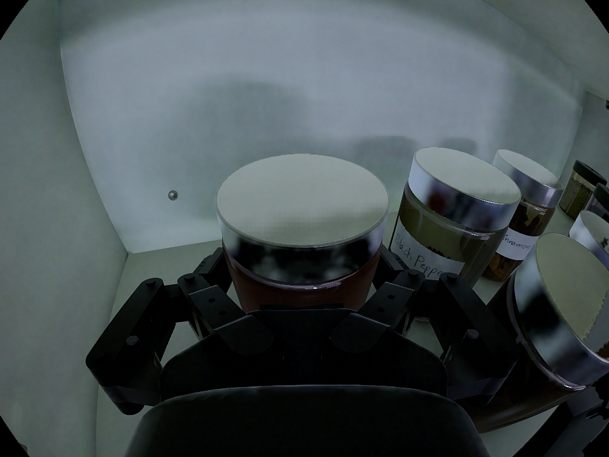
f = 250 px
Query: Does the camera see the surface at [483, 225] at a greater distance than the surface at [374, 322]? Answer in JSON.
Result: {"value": true}
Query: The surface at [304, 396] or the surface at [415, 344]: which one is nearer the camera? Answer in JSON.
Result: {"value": "surface at [304, 396]"}
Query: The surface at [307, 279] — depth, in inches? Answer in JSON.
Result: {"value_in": 3.5}
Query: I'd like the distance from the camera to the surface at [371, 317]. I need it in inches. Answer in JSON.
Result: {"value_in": 2.7}
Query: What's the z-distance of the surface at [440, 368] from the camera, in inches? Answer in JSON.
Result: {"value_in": 2.1}
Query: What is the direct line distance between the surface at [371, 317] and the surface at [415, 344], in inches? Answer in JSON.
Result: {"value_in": 0.7}
